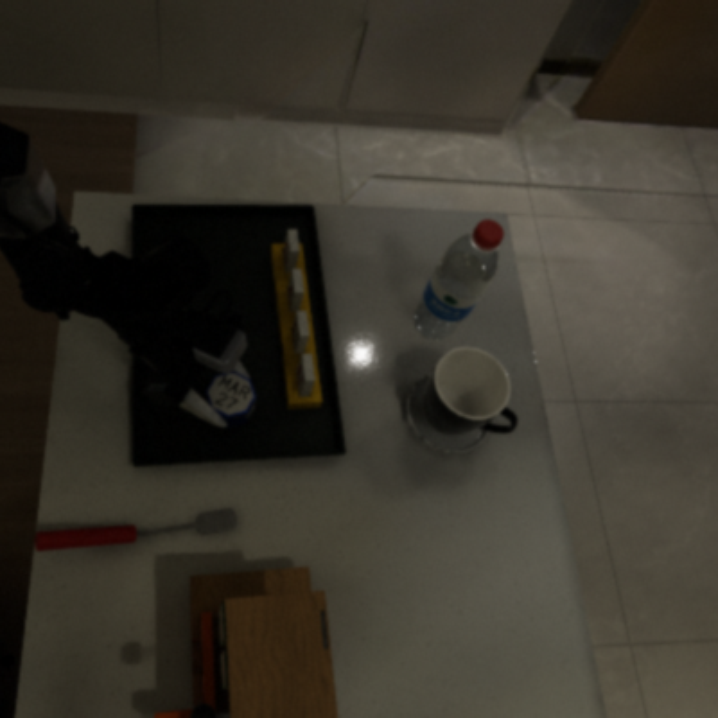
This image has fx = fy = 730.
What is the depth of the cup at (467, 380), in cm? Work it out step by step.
Actual size ≈ 9.8 cm
Edge pixels: (466, 346), (470, 432)
Apparent size = √((470 - 466)² + (432 - 346)²) = 86 px
Distance = focal length · actual size / apparent size = 730 · 9.8 / 86 = 83.2 cm
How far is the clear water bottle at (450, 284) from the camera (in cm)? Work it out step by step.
Actual size ≈ 6.2 cm
Edge pixels: (432, 272), (477, 302)
Apparent size = √((477 - 432)² + (302 - 272)²) = 54 px
Distance = focal length · actual size / apparent size = 730 · 6.2 / 54 = 83.8 cm
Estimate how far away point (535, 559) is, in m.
0.843
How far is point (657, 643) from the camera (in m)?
1.676
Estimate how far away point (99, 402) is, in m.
0.847
